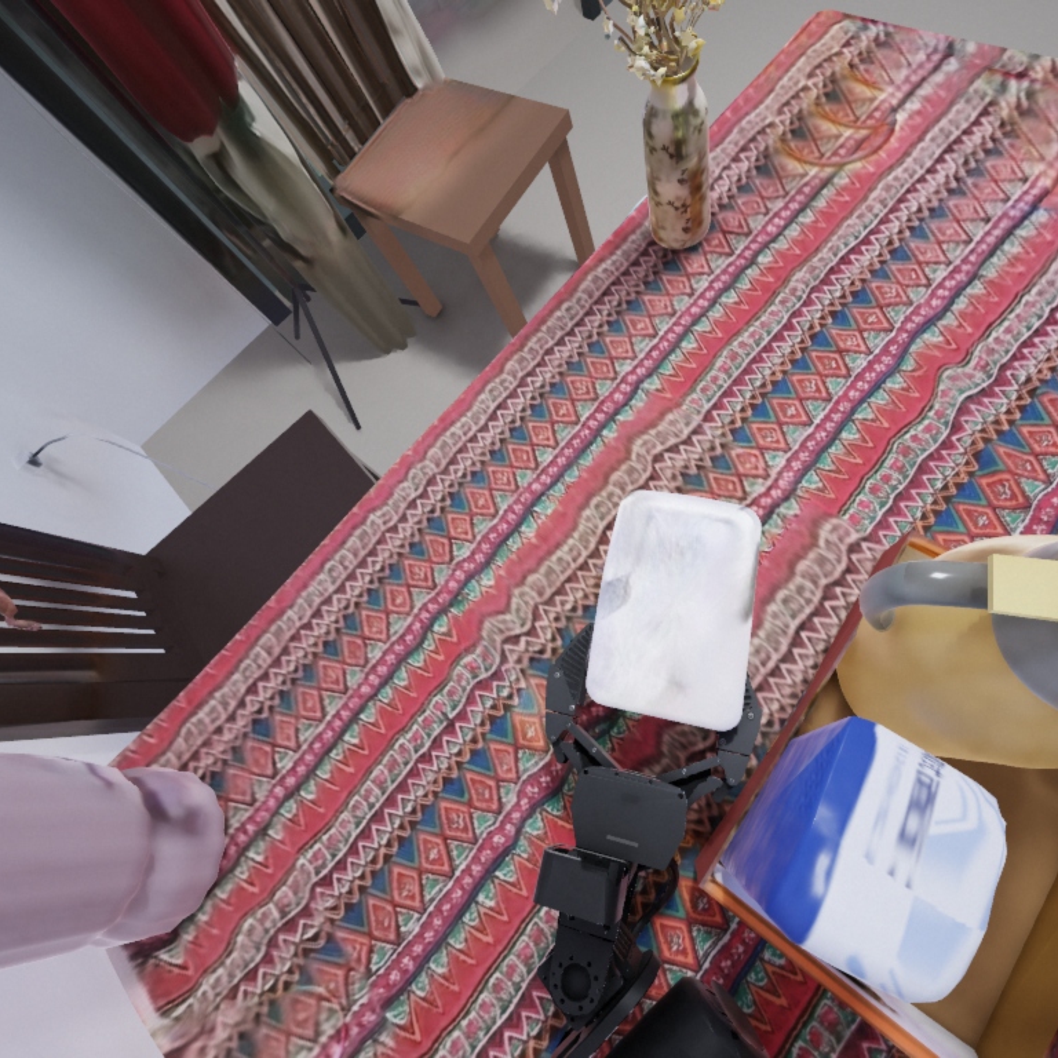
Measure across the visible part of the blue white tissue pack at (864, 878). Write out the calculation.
Actual size: about 11.4 cm
Edge pixels: (818, 957), (936, 757)
Apparent size = sqrt((936 - 818)^2 + (957 - 757)^2) = 232 px
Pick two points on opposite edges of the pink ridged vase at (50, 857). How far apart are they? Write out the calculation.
Actual size: about 14.6 cm
Edge pixels: (50, 756), (50, 958)
Apparent size = 958 - 756 = 202 px
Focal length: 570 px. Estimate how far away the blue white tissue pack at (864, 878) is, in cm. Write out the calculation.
Distance = focal length * actual size / apparent size = 570 * 11.4 / 232 = 28.0 cm
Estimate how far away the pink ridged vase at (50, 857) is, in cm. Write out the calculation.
Distance = focal length * actual size / apparent size = 570 * 14.6 / 202 = 41.2 cm
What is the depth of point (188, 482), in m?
1.68
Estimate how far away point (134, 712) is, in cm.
74.5
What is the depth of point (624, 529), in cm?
45.7
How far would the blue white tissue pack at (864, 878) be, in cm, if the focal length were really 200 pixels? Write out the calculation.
Distance = focal length * actual size / apparent size = 200 * 11.4 / 232 = 9.8 cm
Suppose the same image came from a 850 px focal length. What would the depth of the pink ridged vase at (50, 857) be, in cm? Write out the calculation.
Distance = focal length * actual size / apparent size = 850 * 14.6 / 202 = 61.4 cm
